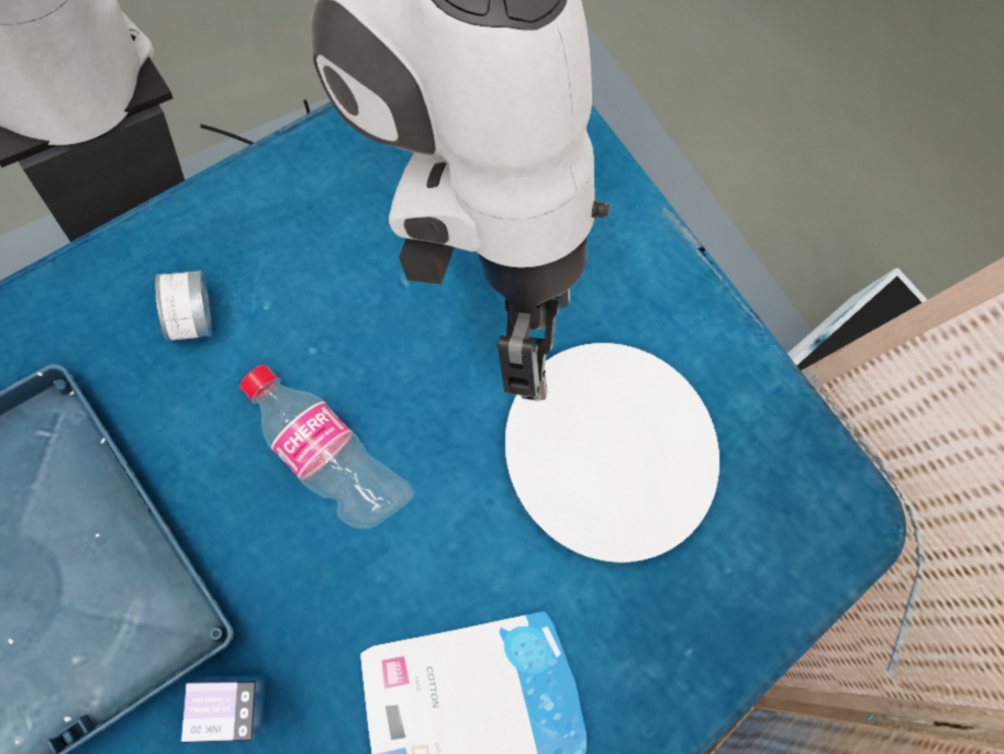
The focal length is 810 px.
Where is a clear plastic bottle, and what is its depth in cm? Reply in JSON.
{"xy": [365, 494], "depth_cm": 66.3}
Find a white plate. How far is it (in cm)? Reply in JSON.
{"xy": [582, 475], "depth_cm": 75.7}
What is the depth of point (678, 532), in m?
0.746
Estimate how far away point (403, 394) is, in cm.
75.6
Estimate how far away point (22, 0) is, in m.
0.619
